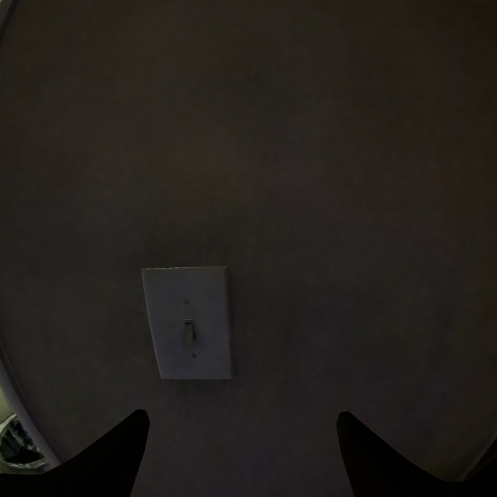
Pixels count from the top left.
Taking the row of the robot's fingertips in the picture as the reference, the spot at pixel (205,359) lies above it.
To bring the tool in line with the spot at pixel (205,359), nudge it left.
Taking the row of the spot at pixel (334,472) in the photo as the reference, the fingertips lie above it.
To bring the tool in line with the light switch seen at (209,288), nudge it left.
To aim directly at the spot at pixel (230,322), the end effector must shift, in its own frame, down.
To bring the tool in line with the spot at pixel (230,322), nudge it left.
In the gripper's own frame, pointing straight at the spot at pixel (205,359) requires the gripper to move down.
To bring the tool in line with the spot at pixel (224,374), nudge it left.
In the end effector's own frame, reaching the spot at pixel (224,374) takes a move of 0.9 inches to the left, 3.3 inches down and 5.2 inches forward.
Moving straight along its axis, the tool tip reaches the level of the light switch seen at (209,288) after 5.4 inches.
